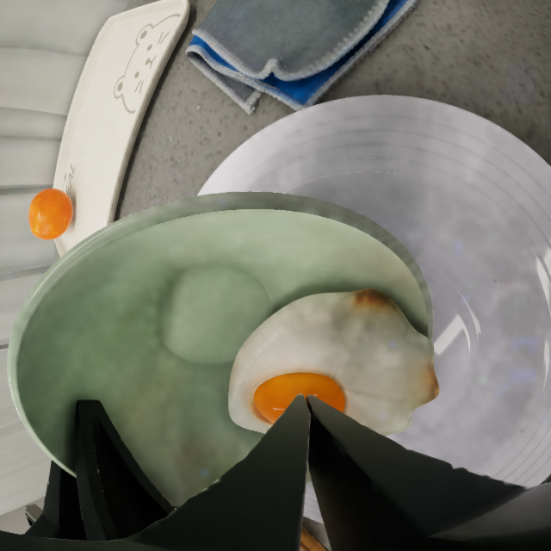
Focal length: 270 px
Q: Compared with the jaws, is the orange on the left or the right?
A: Left
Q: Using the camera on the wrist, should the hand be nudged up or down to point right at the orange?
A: Up
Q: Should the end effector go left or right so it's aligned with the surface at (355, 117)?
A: Right
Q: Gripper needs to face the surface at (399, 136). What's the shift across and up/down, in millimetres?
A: Right: 34 millimeters and up: 87 millimeters
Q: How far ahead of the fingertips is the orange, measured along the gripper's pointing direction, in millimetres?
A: 208 millimeters
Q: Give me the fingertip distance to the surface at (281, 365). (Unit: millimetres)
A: 36 millimeters
